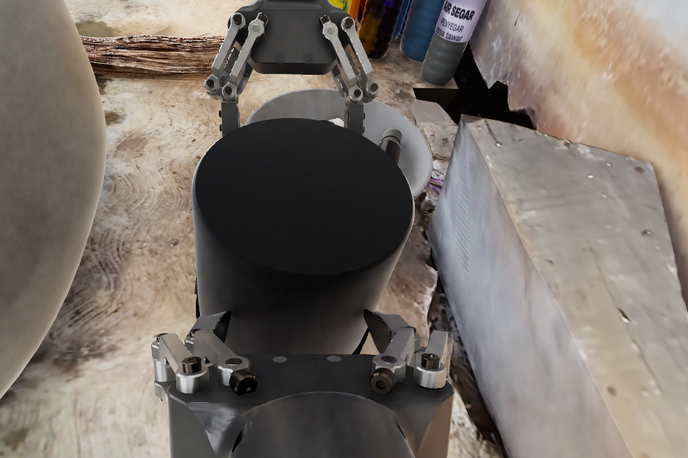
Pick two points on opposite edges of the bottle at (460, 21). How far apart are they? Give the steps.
Real size ≈ 6.0 cm
Endpoints: (440, 13), (474, 27)
Size in pixels = √((474 − 440)² + (27 − 13)²) = 37 px
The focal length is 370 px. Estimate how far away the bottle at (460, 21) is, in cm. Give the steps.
Depth = focal length × real size ÷ size in pixels = 370 × 6.0 ÷ 37 = 60.0 cm
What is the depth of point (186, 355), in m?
0.129
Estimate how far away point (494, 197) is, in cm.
29.6
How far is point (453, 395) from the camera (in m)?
0.119
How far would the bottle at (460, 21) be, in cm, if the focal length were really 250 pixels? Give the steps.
Depth = focal length × real size ÷ size in pixels = 250 × 6.0 ÷ 37 = 40.5 cm
